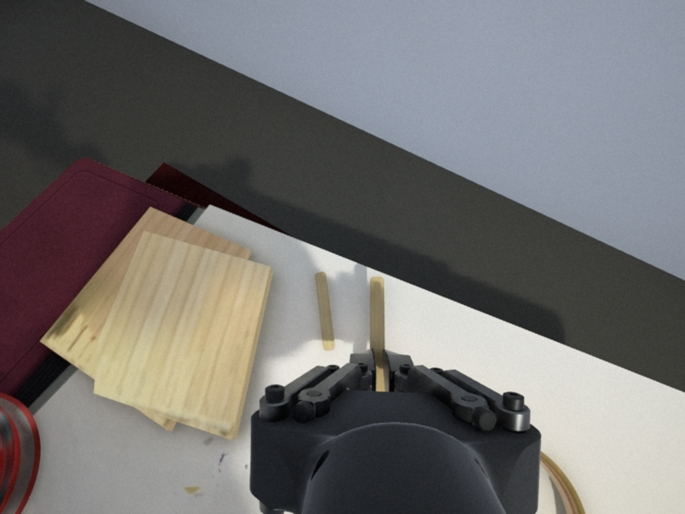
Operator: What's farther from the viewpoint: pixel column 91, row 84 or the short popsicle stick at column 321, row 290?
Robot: Pixel column 91, row 84
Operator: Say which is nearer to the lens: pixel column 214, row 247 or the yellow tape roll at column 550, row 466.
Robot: The yellow tape roll at column 550, row 466
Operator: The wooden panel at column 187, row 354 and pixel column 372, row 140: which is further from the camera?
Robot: Pixel column 372, row 140
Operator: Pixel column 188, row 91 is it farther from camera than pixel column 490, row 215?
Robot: Yes
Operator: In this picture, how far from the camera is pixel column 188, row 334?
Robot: 25.5 cm
